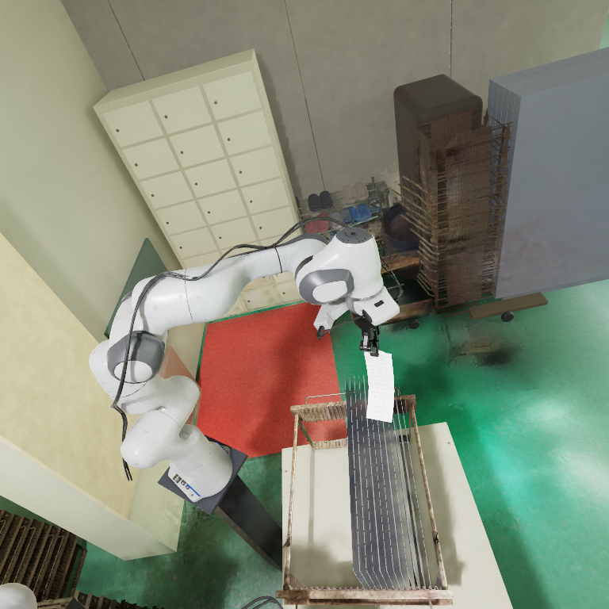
Question: How far into the scene is pixel 98,217, counting from the camera? Roughly is fine. Say it as you would aloud.
Answer: Two hundred fifteen centimetres

Question: In terms of depth, which comes first from the camera: the rusty metal rack at 340,411 or the paper sheet at 379,383?
Answer: The paper sheet

Question: pixel 400,608 or pixel 9,216 nearer to camera
Answer: Pixel 400,608

Question: How far is pixel 291,251 from where the picture was taken? Roughly is fine. Say it as you would aloud.
Answer: Eighty-four centimetres

Question: Order pixel 438,323 and pixel 30,243 by distance to the camera: which is closest?
Answer: Pixel 30,243

Question: Find the distance between the rusty metal rack at 340,411 and the paper sheet at 379,383. Roughly is fine. Say it as you would aloud.
Answer: Thirty-two centimetres

